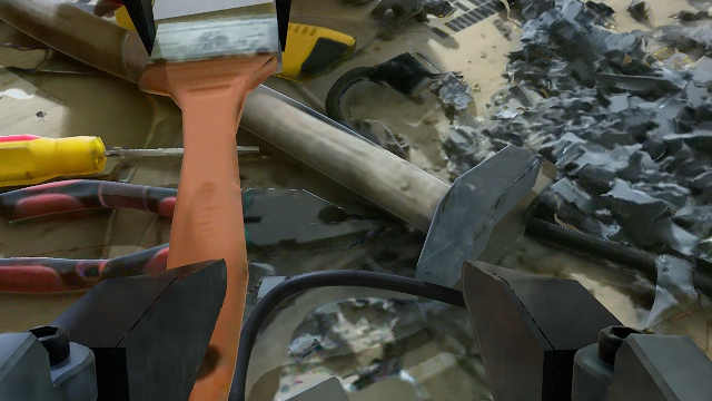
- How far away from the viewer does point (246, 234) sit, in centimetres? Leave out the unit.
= 31.1
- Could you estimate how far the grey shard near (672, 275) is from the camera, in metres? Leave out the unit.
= 0.294
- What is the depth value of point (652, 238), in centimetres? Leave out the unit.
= 30.5
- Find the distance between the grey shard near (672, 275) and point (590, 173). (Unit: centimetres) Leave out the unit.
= 6.5
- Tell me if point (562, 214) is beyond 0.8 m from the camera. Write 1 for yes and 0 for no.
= 0
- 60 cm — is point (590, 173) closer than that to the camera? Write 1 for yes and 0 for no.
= 1
